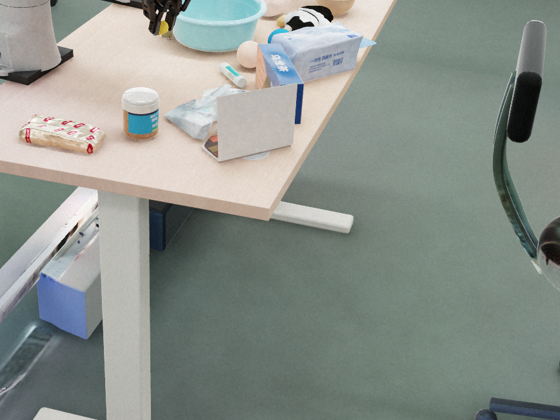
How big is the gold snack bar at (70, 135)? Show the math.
Real span: about 15.2 cm
Edges: (22, 126), (103, 141)
Span in the image = sqrt((103 - 22)^2 + (141 - 126)^2) = 82 px
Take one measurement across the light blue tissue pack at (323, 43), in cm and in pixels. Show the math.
Real span: about 11.6 cm
Edges: (319, 26), (331, 75)
Span in the image = sqrt((331 - 319)^2 + (75 - 26)^2) = 50 px
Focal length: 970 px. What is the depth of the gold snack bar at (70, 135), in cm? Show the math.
Depth = focal length * real span / span in the image = 970 * 15.2 / 82 = 179.8 cm
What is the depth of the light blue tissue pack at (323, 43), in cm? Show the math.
Depth = focal length * real span / span in the image = 970 * 11.6 / 50 = 225.0 cm
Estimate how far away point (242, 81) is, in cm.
208.0
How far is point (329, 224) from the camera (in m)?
3.030
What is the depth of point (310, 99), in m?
2.067
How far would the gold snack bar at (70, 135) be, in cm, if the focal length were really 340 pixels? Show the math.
Depth = focal length * real span / span in the image = 340 * 15.2 / 82 = 63.0 cm
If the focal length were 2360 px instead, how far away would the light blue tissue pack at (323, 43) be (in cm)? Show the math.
Depth = focal length * real span / span in the image = 2360 * 11.6 / 50 = 547.5 cm
